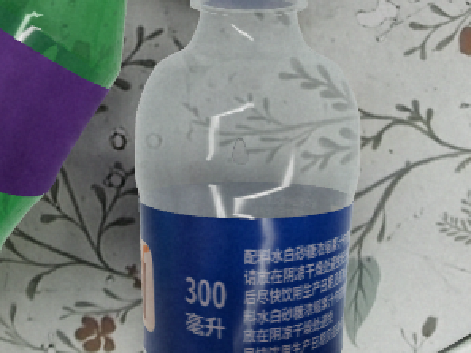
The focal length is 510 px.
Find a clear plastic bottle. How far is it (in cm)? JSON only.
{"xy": [259, 97], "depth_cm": 10.6}
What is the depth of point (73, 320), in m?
0.168
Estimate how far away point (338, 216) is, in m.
0.117
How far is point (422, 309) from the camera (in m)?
0.171
